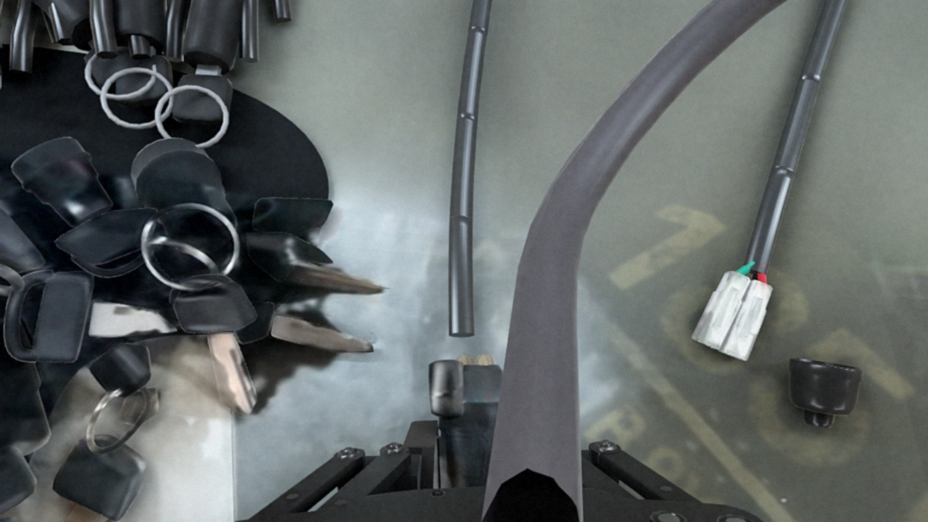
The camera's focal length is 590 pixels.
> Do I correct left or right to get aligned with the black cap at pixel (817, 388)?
I'd say right.
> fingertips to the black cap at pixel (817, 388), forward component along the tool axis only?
Still 0.012 m.
